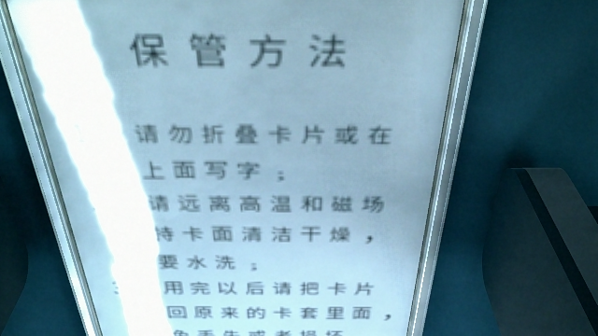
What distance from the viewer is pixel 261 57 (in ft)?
0.24

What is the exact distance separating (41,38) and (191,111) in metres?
0.02

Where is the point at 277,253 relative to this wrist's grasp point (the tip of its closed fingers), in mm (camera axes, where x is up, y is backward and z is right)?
(-6, -1, 3)

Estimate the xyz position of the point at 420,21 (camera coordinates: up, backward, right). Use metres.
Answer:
(0.017, -0.069, 0.014)

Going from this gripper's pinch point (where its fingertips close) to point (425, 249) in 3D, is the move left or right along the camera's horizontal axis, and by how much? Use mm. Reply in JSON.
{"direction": "right", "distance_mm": 25}

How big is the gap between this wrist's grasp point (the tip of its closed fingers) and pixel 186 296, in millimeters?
19

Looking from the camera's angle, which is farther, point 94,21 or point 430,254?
point 430,254

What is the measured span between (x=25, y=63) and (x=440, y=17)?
4.9 cm

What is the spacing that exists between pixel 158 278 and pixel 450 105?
0.05m

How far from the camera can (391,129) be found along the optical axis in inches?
3.07

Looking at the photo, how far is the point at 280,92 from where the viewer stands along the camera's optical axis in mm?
75

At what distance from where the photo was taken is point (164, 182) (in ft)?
0.27

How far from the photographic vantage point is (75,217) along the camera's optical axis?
8.7cm

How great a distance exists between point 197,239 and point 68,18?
36 mm

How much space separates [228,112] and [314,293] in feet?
0.12

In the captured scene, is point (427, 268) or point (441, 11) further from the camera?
point (427, 268)

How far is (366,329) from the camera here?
10.1cm

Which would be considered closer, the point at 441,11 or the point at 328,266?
the point at 441,11

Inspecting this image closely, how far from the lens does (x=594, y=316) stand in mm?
60

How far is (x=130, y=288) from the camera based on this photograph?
0.10 meters

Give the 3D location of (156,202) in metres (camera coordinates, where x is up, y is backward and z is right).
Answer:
(-0.005, -0.085, -0.020)

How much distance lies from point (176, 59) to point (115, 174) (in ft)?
0.07

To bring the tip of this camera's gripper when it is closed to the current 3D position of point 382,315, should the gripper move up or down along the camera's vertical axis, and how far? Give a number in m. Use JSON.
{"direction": "down", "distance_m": 0.018}

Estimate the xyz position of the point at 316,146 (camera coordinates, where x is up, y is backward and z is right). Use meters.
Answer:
(0.003, -0.080, 0.002)

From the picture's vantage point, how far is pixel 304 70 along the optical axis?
2.88 inches
